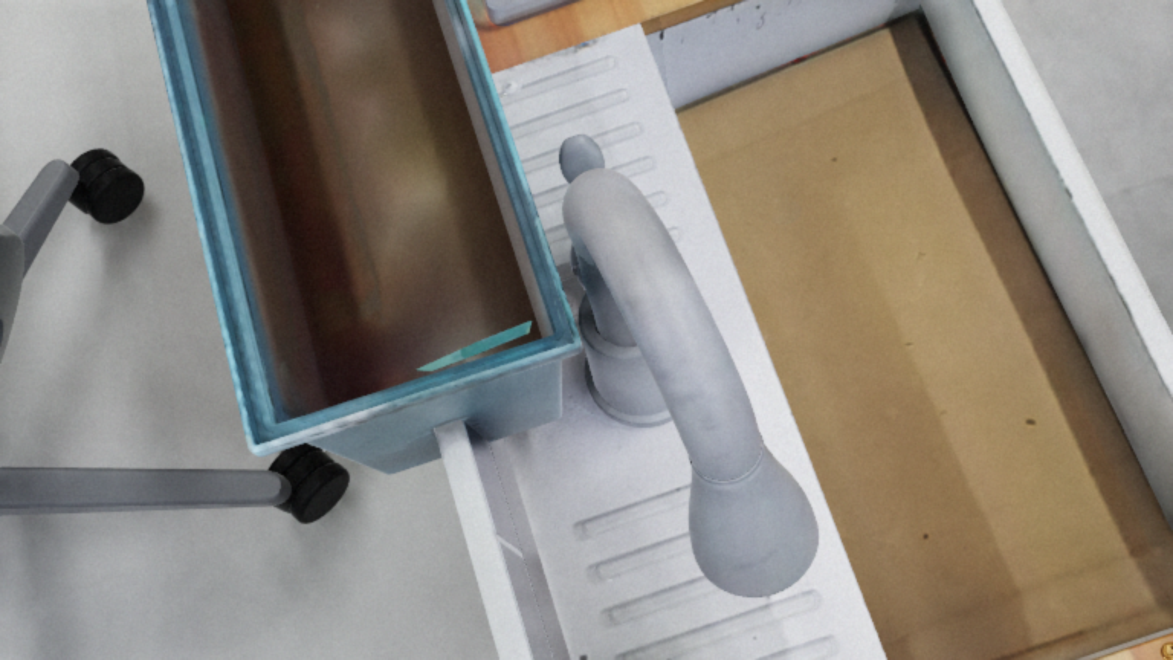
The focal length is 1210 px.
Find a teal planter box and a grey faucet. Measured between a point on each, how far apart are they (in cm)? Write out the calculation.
Teal planter box: at (410, 249), depth ≈ 42.9 cm
Grey faucet: at (755, 520), depth ≈ 32.3 cm
Gap across the image ≈ 13.4 cm
Depth gap = 42.9 - 32.3 = 10.6 cm
Distance = √(gap across the image² + depth gap²) = √(13.4² + 10.6²) = 17.1 cm
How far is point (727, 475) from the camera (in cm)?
30.8
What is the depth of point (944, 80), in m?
0.621
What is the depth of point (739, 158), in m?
0.638
